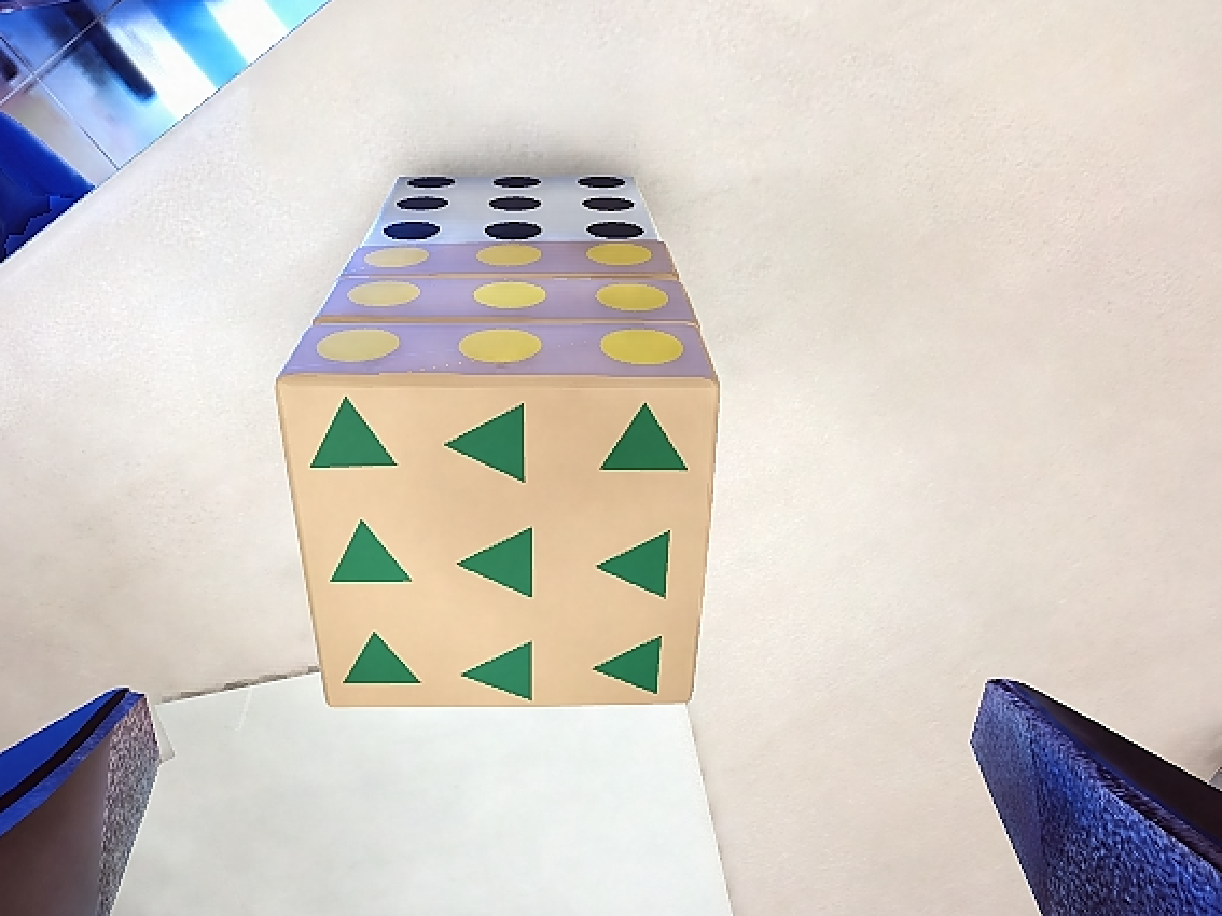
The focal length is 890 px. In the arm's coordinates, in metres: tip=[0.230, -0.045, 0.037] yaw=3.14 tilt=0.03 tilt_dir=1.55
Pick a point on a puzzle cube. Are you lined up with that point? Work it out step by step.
Puzzle cube: at (505, 505)
Going straight down, the gripper lands at: (560, 516)
Gap right in the image ≈ -0.007 m
Gap up in the image ≈ 0.002 m
Image right, in the arm's axes = (cos(yaw), sin(yaw)) = (cos(3.14), sin(3.14)) = (-1.000, 0.002)
Image up, in the arm's axes = (-sin(yaw), cos(yaw)) = (-0.002, -1.000)
Move = gap right * image right + gap up * image up = -0.007 * (-1.000, 0.002) + 0.002 * (-0.002, -1.000) = (0.007, -0.002) m
Target = tip + move = (0.230, -0.045) + (0.007, -0.002) = (0.237, -0.047) m
Distance to move = sqrt(0.007^2 + (-0.002)^2) = 0.007 m
Lined up (within 0.02 m)? 0.007 < 0.02, so yes
